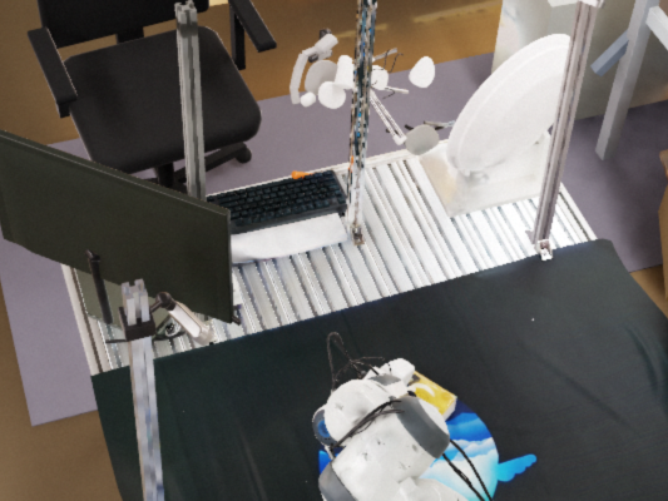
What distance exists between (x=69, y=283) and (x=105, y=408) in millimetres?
352

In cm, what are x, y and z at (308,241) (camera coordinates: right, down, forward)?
(-5.8, -2.2, 291.5)

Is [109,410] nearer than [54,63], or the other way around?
[109,410]

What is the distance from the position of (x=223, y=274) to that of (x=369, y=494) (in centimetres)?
70.1

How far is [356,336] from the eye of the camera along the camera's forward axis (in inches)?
108.37

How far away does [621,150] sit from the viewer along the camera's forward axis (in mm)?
4183

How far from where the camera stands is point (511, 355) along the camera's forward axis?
2733 mm

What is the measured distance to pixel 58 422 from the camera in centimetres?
345.2

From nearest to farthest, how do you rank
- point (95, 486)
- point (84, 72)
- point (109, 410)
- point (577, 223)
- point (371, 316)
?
point (109, 410), point (371, 316), point (577, 223), point (95, 486), point (84, 72)

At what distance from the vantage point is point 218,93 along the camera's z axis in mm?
3584

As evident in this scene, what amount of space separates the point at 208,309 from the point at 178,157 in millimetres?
1030

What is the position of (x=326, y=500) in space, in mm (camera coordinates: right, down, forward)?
(-11, 375, 1900)

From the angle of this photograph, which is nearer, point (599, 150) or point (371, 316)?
point (371, 316)

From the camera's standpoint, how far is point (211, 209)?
231.7 cm

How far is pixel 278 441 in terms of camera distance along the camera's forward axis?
8.452ft

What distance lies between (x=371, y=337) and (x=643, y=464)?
625 millimetres

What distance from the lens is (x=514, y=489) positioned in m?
2.522
